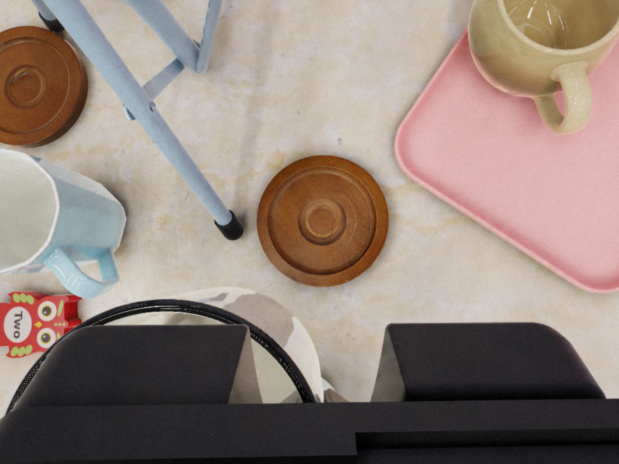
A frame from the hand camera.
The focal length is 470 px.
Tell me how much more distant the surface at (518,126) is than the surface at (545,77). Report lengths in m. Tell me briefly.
By about 0.066 m.

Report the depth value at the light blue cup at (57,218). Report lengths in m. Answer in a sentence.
Its depth is about 0.315 m.

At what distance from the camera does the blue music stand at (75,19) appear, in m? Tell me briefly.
Maybe 0.217 m.

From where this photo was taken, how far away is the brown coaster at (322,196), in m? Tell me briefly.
0.400 m, roughly.

